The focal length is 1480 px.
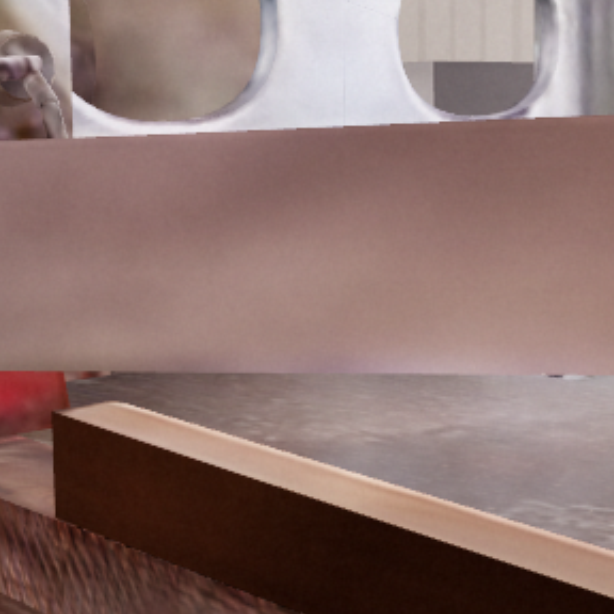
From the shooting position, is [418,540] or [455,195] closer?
[455,195]

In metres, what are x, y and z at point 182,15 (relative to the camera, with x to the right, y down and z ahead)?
(-0.101, -0.235, 1.192)

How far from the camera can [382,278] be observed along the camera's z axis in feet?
0.365

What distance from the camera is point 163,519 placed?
1.374 ft

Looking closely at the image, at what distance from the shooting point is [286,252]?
11.5cm

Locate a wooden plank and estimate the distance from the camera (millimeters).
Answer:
(331,235), 114 millimeters

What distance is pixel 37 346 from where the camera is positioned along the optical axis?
0.117 m

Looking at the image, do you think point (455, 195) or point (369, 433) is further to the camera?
point (369, 433)

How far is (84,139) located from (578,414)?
670 mm

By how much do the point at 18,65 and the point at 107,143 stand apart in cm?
56.3

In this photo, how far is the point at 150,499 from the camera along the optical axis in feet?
1.388

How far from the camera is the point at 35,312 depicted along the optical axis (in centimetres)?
11.9

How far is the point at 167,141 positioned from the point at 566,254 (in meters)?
0.035

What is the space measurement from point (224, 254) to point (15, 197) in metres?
0.020

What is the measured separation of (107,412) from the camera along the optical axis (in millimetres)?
460

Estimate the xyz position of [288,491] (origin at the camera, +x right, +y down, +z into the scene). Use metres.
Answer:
(-0.005, 0.046, 0.373)

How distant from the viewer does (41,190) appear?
0.406 feet
